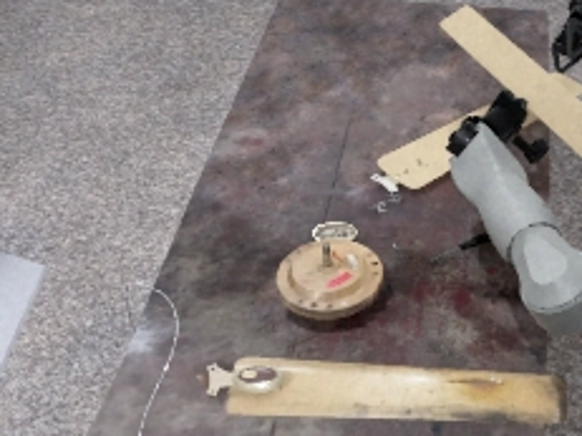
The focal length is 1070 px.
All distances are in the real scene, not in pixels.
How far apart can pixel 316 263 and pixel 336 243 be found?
0.275 ft

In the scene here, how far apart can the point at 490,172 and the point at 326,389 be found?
1.517 feet

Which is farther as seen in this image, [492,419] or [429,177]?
[429,177]

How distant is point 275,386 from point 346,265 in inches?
10.49

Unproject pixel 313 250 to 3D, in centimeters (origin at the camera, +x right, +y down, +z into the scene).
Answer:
(4.3, 6.1, 199.7)

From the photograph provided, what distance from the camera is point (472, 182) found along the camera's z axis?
1.78 meters

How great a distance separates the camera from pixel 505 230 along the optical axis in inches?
64.86

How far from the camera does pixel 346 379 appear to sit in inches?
72.37

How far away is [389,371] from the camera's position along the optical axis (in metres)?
1.84

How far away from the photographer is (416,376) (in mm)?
1826

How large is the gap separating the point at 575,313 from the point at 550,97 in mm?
698

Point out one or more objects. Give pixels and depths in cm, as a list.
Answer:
- tan motor housing [343, 286]: 191.4 cm

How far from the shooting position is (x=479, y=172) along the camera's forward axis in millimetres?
1773

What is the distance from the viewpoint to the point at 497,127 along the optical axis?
1926mm

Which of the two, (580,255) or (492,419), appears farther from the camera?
(492,419)

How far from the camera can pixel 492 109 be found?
1971 millimetres

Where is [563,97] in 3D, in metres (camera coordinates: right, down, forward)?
(0.544, -0.242, 2.089)

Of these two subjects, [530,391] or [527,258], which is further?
[530,391]
